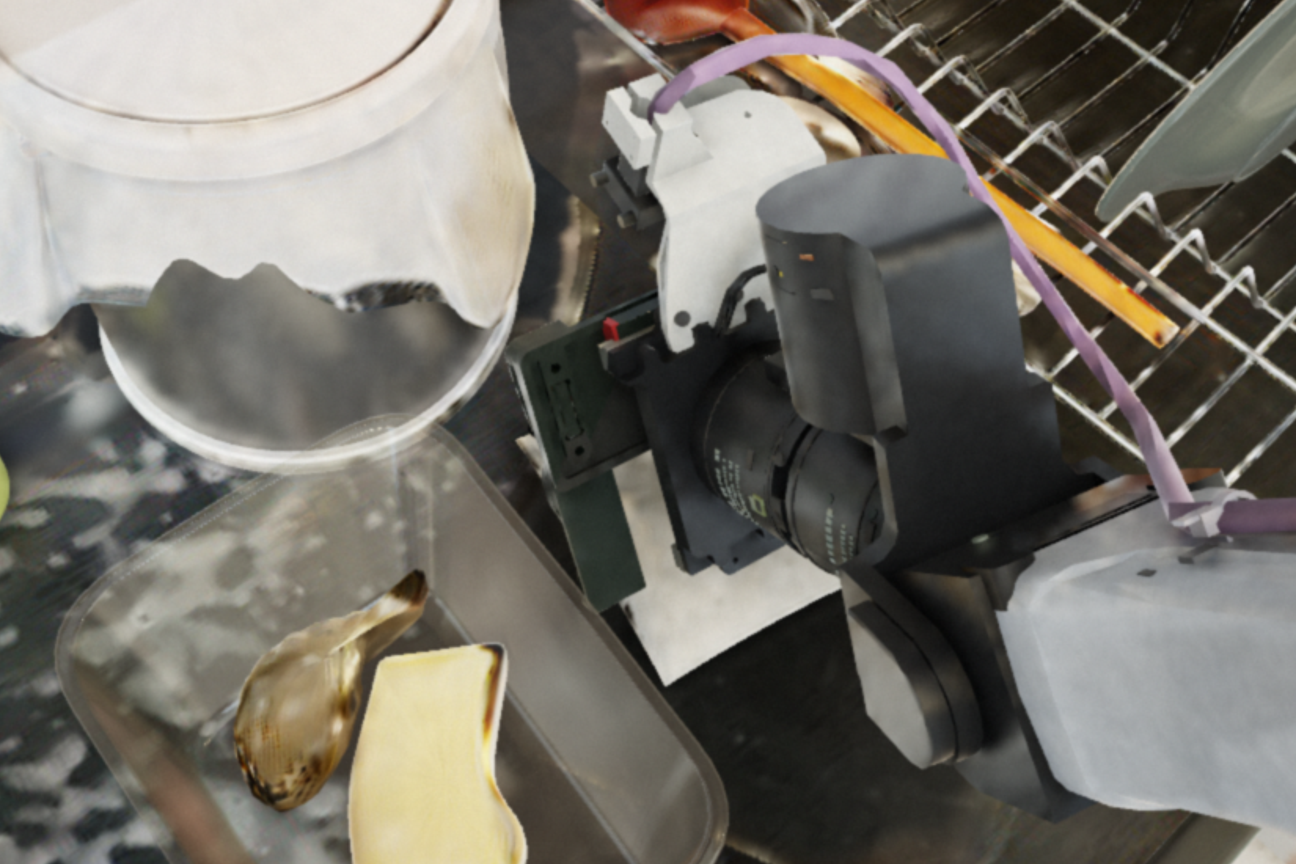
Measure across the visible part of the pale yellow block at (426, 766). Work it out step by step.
True size: about 4.8 cm
Edge pixels: (350, 775), (494, 759)
Apparent size = sqrt((494 - 350)^2 + (775 - 759)^2) = 145 px
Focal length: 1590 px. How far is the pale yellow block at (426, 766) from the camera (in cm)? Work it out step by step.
Depth = focal length * true size / apparent size = 1590 * 4.8 / 145 = 52.6 cm
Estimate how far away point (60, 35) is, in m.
0.495
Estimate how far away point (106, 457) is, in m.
0.624
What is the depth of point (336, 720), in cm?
54.6
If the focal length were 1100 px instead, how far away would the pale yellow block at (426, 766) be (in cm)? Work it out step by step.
Depth = focal length * true size / apparent size = 1100 * 4.8 / 145 = 36.4 cm
